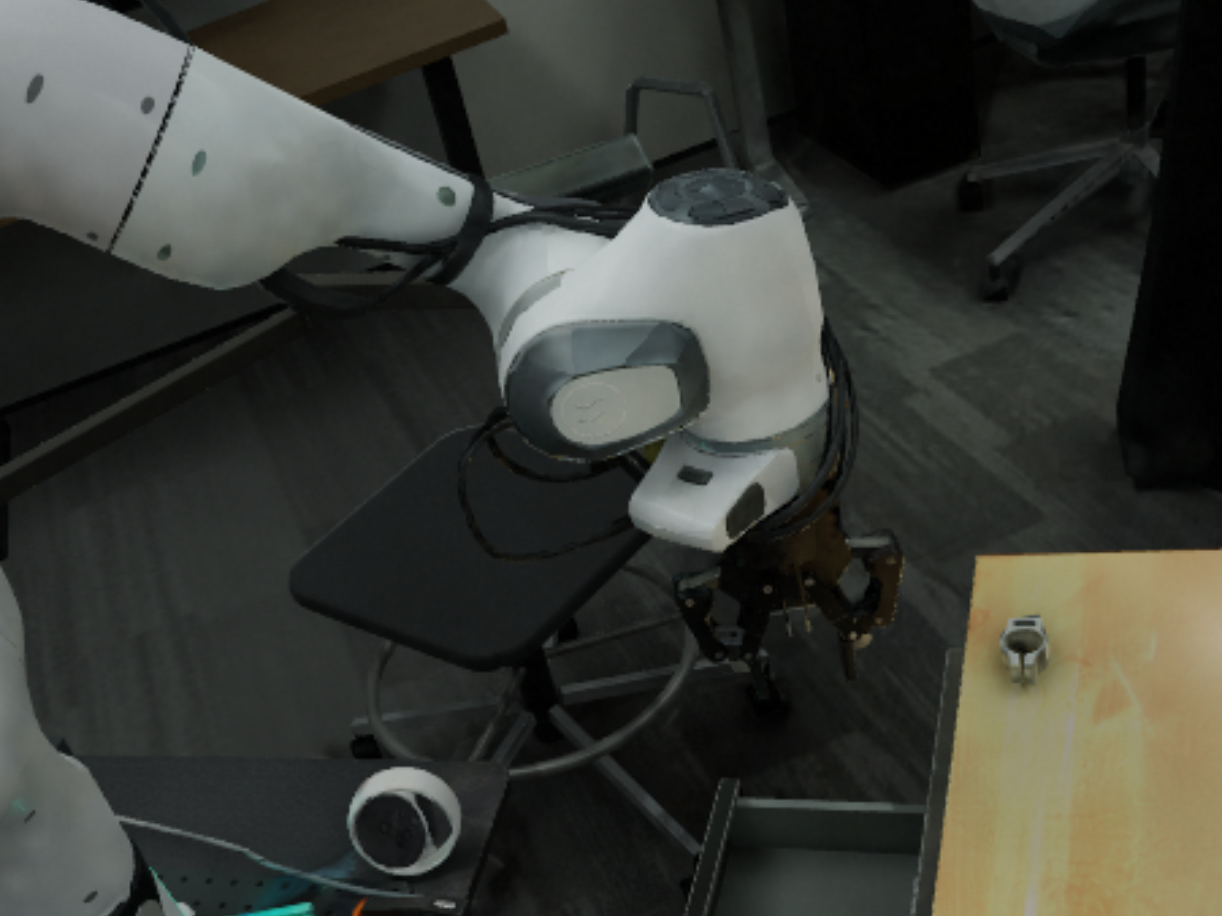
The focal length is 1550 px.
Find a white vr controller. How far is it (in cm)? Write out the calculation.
Pixel: (375, 817)
Edge pixels: (346, 821), (459, 821)
Size in the image = 459 - 346 = 113 px
Physical size ≈ 9.2 cm
Depth = focal length · physical size / size in the image = 1550 · 9.2 / 113 = 126.2 cm
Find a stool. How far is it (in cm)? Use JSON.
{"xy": [429, 554], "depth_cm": 207.2}
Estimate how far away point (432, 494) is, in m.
2.18
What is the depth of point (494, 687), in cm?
261.6
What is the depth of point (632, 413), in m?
0.82
